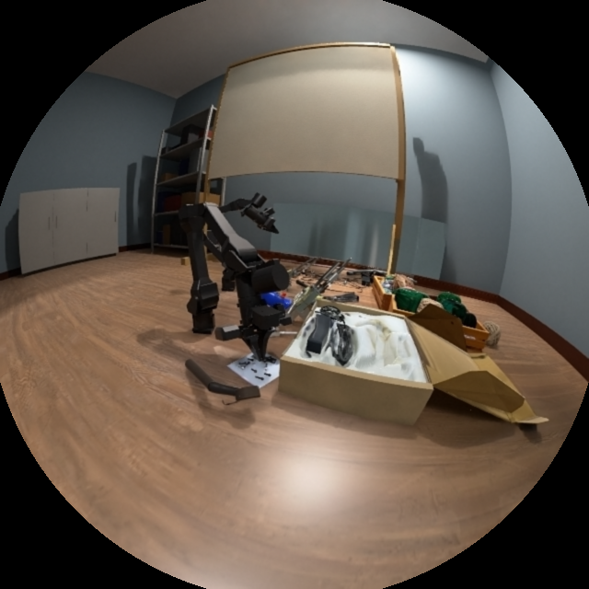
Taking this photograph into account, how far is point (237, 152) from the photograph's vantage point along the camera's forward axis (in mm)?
1472

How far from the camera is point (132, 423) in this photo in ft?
0.841

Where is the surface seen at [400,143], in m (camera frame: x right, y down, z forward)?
(0.734, -1.045, 1.069)

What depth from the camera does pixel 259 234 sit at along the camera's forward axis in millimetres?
2202

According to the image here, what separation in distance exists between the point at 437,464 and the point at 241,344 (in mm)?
567

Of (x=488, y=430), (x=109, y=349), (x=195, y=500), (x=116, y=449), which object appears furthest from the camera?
(x=109, y=349)

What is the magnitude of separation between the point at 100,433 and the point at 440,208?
7.425ft

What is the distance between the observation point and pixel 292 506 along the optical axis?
0.183 metres

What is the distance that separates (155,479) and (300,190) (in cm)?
217.7

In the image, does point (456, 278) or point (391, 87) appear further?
point (456, 278)

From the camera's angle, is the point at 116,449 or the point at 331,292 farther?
the point at 331,292

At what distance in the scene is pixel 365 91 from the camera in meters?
1.006

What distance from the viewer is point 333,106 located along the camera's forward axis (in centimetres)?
112.8

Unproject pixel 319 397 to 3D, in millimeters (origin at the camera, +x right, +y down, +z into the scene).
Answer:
(50, 202, 381)

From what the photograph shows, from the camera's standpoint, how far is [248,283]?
46.6 cm

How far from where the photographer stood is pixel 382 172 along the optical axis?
1182 mm

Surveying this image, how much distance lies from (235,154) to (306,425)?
1915 mm
